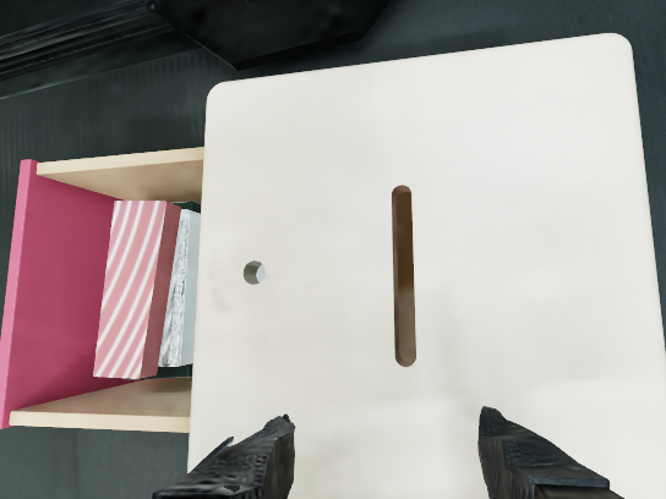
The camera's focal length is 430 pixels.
### Please estimate the real-world length of the toy tuna slice located at <127, 307>, taking its longest visible dimension. Use mm. Tell me briefly.
Best guess, 74 millimeters.

### narrower than 10 millimeters, the toy tuna slice located at <127, 307>? True or false?
False

### i need the depth for the toy tuna slice located at <127, 307>
Use mm. Tell me briefly.
179 millimeters, roughly.

